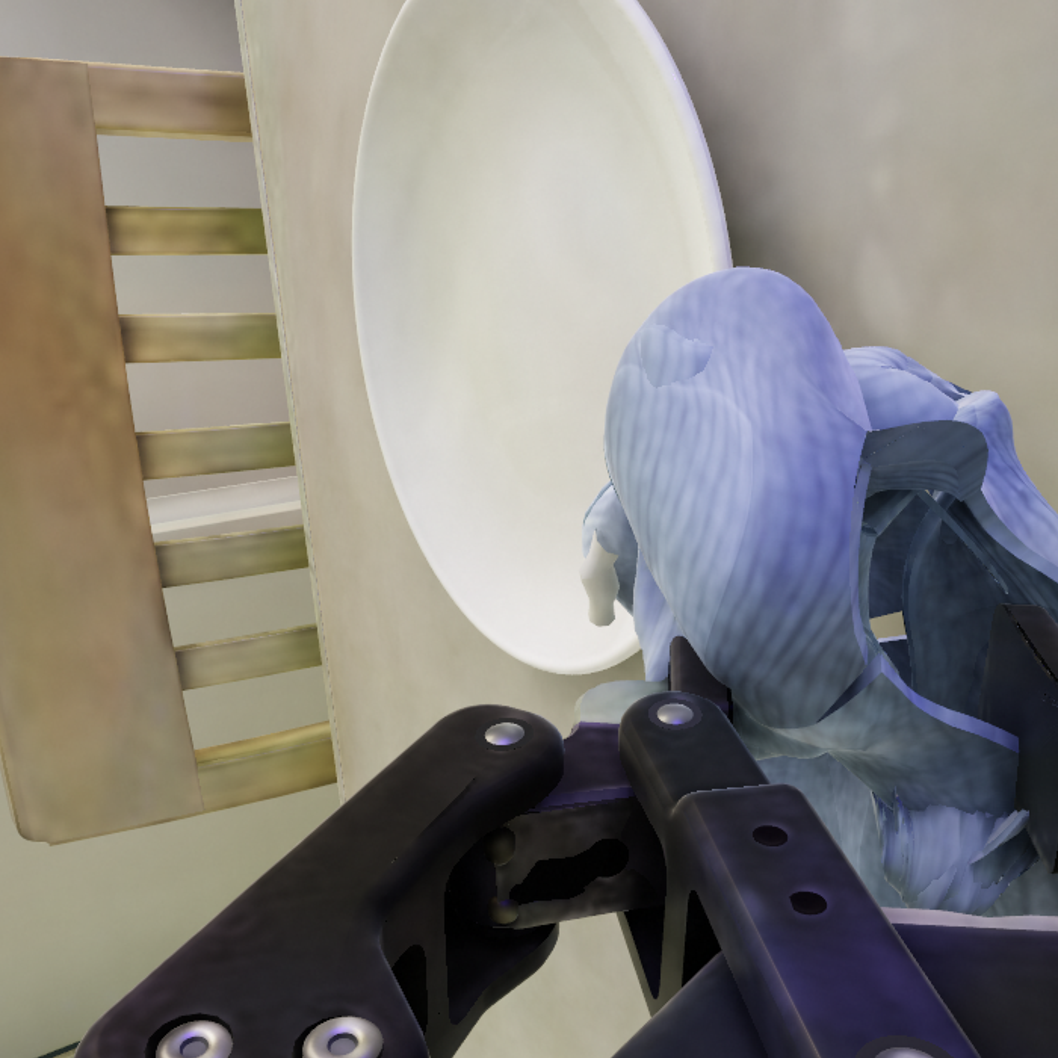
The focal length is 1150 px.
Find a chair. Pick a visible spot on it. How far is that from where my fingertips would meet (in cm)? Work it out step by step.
Where the fingertips would meet: pixel (848, 652), depth ~ 17.3 cm
Chair: pixel (53, 428), depth ~ 61.8 cm
Ahead = object depth - fingertip depth = 61.8 - 17.3 = 44.5 cm
Right of the fingertips ~ -34.2 cm
Down from the fingertips ~ -8.1 cm
Straight-line distance = sqrt(ahead**2 + right**2 + down**2) = sqrt(44.5**2 + (-34.2)**2 + (-8.1)**2) = 56.7 cm
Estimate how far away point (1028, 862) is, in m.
0.15
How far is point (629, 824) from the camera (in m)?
0.12
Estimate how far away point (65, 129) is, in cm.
58.5
